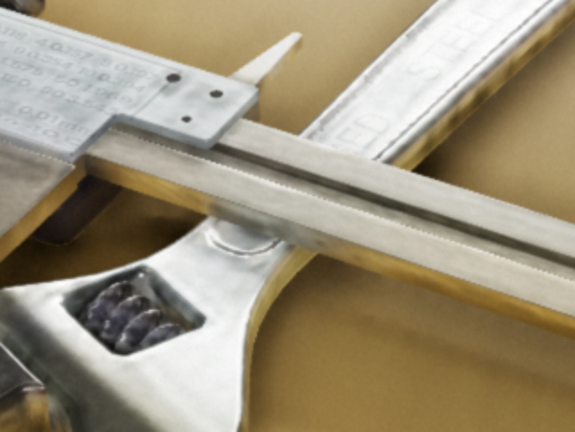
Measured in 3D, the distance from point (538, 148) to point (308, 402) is 5.8cm.
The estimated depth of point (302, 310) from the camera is 30.0cm.
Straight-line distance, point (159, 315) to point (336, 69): 6.8cm.
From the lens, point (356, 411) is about 28.5cm away.
